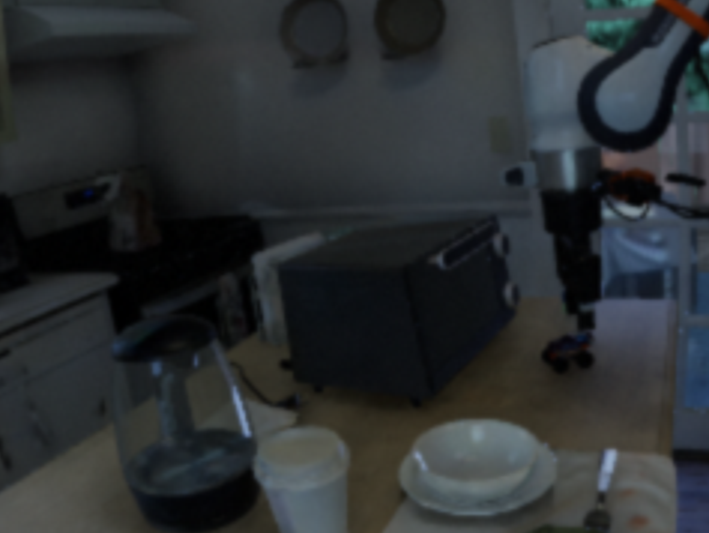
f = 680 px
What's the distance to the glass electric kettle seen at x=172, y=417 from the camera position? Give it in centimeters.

64.5 centimetres

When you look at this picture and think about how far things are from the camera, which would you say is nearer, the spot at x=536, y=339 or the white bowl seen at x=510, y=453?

The white bowl seen at x=510, y=453

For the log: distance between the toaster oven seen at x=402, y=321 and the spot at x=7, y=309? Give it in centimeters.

138.0 centimetres

